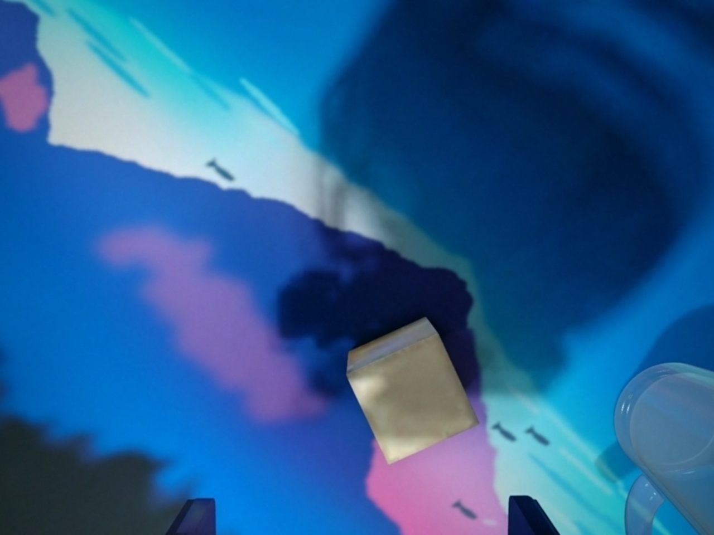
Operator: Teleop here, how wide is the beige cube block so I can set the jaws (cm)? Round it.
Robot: 5 centimeters
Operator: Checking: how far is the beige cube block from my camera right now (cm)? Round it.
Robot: 26 centimeters
